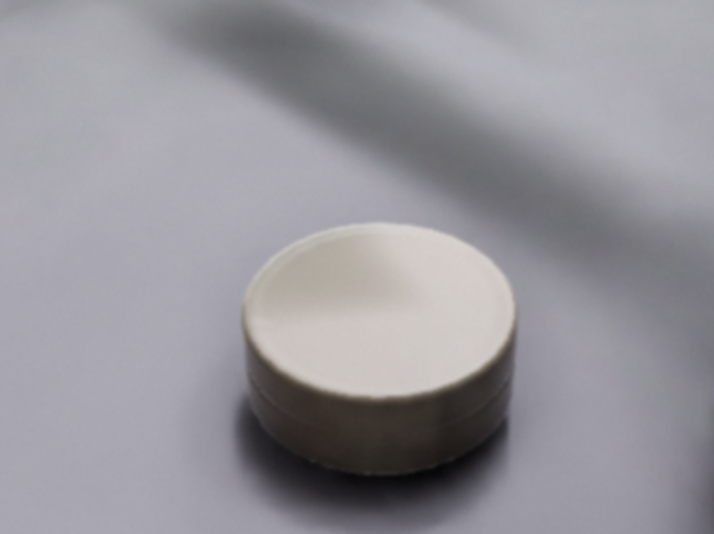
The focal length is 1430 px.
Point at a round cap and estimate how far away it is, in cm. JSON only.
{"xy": [373, 382], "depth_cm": 16.3}
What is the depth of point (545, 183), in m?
0.214
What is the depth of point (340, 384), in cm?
16.3
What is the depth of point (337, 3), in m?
0.261
